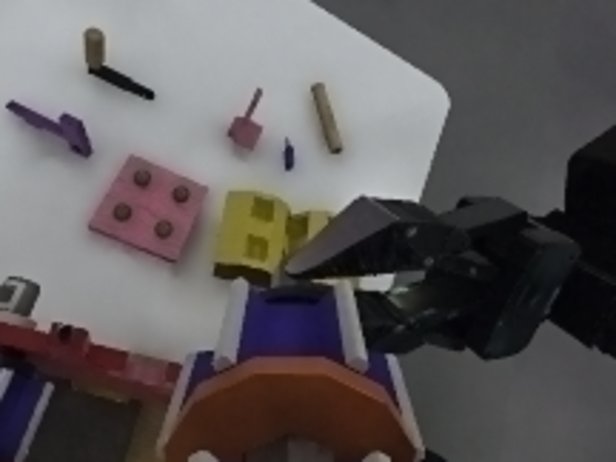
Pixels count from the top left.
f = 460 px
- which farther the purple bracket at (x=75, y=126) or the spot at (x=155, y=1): The spot at (x=155, y=1)
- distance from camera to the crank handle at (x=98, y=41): 44.6 cm
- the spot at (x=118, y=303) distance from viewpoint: 42.5 cm
